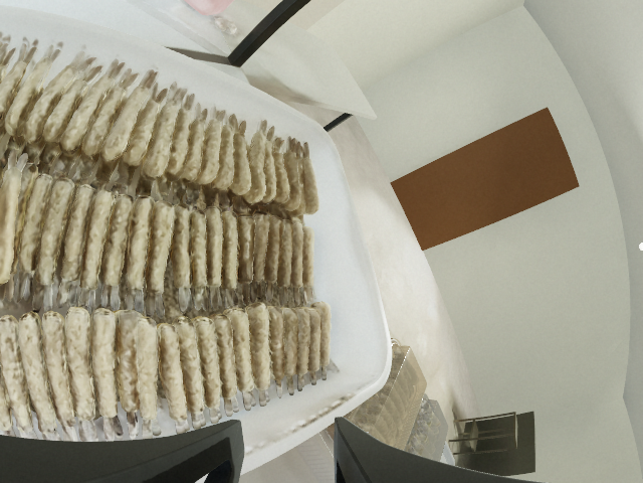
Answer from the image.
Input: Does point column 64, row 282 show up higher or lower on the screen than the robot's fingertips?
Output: Point column 64, row 282 is higher in the image.
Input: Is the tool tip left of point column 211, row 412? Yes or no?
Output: no
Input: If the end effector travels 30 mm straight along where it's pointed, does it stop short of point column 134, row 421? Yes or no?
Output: yes
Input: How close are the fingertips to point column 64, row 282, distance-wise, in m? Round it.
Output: Around 0.17 m to point column 64, row 282.
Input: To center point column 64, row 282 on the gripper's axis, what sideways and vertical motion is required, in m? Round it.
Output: Move the gripper 0.16 m to the left and 0.04 m up.
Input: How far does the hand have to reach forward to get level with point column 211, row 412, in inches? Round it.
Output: Approximately 4 in.
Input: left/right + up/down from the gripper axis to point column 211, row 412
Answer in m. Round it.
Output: In the tool frame, pointing the fingers straight at point column 211, row 412 calls for a shift of 0.07 m to the left and 0.06 m down.
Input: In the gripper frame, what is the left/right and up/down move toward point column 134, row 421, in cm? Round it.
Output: Aligning the claw with point column 134, row 421 in the gripper frame takes 11 cm to the left and 5 cm down.
